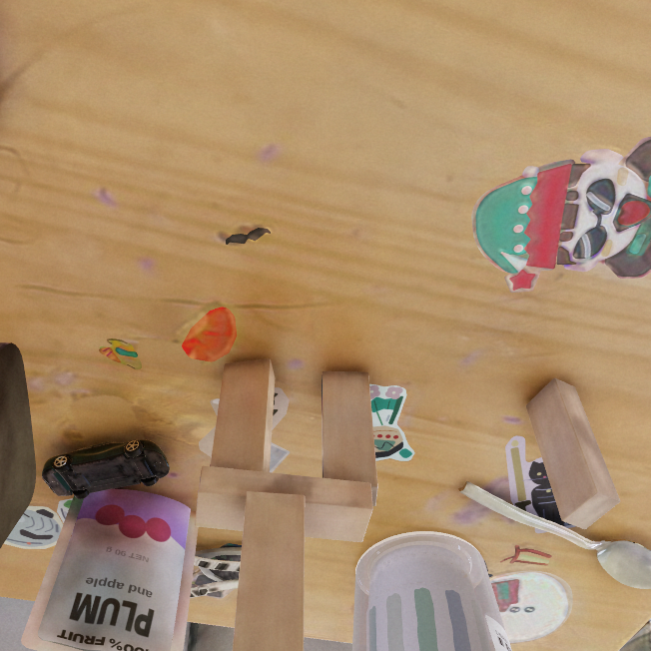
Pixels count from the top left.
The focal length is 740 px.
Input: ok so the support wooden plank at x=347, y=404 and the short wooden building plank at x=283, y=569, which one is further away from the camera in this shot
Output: That's the support wooden plank.
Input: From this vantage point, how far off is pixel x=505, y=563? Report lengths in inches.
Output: Maybe 20.0 inches.
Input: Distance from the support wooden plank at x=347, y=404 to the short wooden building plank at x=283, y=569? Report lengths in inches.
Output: It's about 4.2 inches.
